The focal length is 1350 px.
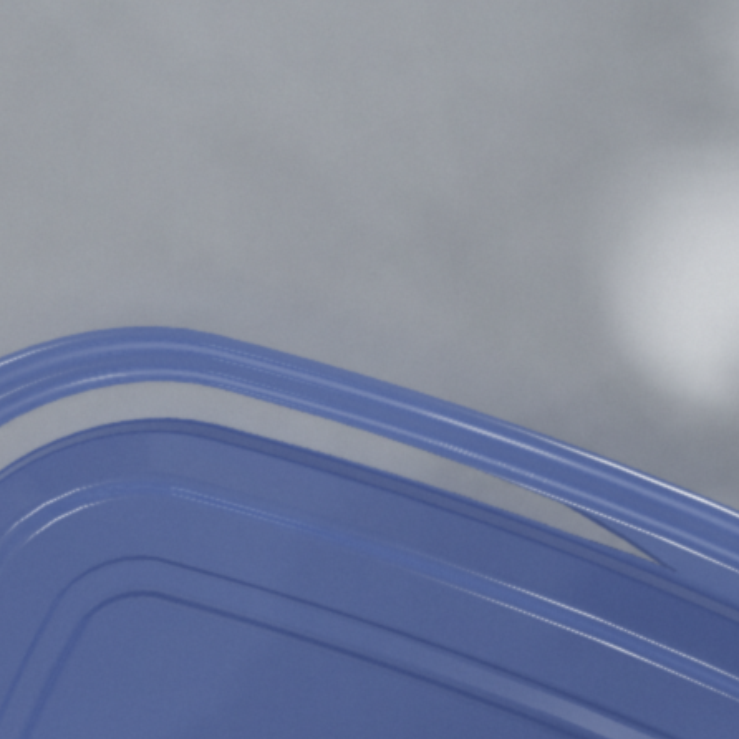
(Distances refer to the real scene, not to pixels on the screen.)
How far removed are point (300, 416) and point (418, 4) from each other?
0.175 ft

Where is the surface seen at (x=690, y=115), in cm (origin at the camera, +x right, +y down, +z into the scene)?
(4.0, -3.1, 16.9)

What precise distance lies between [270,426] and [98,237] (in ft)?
0.10

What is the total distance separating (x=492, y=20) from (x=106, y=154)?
0.166ft

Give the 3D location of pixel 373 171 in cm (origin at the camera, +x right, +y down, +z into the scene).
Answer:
(0.1, -2.4, 16.9)

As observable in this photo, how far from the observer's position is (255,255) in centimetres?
16.8

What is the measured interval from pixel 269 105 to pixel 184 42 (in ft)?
0.04

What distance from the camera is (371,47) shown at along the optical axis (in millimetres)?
171

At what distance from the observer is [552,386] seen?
166 millimetres

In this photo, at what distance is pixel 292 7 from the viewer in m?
0.17

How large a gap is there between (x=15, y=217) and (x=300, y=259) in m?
0.04

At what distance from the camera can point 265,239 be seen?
16.8cm

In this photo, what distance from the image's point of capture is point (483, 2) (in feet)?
0.56

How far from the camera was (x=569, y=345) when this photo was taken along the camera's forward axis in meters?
0.17

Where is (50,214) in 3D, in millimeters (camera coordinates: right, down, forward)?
(-39, -19, 169)

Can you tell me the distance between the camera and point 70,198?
0.17m

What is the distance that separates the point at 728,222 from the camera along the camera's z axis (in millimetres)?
167
